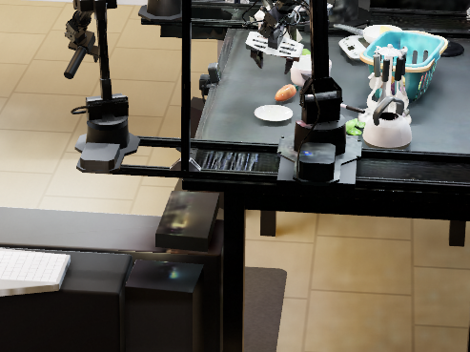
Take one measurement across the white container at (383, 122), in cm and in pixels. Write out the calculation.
Physical size ≈ 10.3 cm
Endpoints: (367, 122), (408, 122)
Size in the image = 408 - 367 = 41 px
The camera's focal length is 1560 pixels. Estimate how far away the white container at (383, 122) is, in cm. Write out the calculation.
Distance = focal length * physical size / size in the image = 1560 * 10.3 / 41 = 391.9 cm
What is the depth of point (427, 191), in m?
3.699
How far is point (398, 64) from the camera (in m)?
4.002
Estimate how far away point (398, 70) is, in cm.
400.5
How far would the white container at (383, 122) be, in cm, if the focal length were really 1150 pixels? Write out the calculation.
Distance = focal length * physical size / size in the image = 1150 * 10.3 / 41 = 288.9 cm
